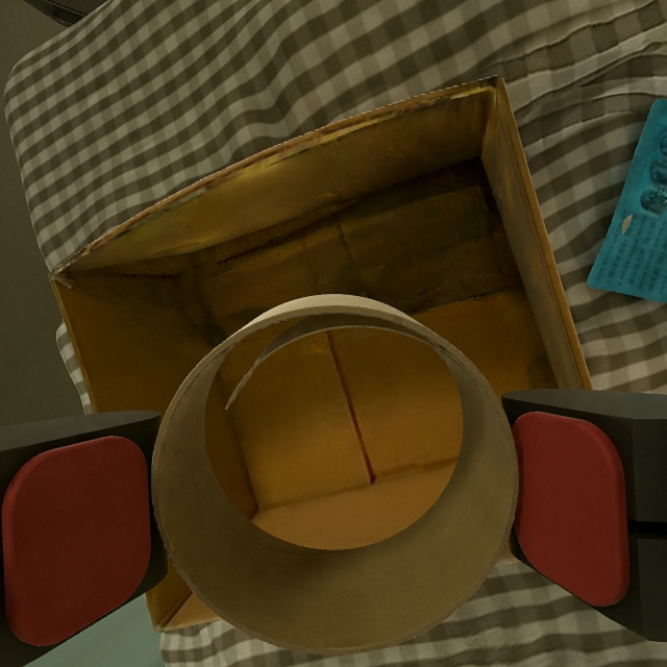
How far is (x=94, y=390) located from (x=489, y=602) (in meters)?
0.240

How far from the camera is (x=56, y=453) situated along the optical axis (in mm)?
91

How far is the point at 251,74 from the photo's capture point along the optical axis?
29.4cm

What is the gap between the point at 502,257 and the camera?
0.920 ft

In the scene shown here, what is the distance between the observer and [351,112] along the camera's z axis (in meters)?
0.280

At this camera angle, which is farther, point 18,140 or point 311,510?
point 18,140

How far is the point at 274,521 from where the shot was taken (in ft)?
0.992

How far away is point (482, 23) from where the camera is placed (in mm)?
245

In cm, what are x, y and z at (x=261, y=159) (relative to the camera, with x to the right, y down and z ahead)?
(-2.9, -7.0, 20.3)

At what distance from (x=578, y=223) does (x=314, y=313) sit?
8.83 inches

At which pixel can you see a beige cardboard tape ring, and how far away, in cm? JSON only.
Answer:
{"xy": [203, 545], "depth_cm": 12.4}

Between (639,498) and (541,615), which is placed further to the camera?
(541,615)

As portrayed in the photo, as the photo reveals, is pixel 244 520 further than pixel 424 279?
No

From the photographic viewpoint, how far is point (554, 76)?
0.254 meters

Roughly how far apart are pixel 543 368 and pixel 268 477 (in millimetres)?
181

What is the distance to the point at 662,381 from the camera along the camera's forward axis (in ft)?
0.889

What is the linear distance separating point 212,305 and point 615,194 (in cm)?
24.5

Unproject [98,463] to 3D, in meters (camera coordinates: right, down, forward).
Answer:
(-0.046, 0.026, 0.098)
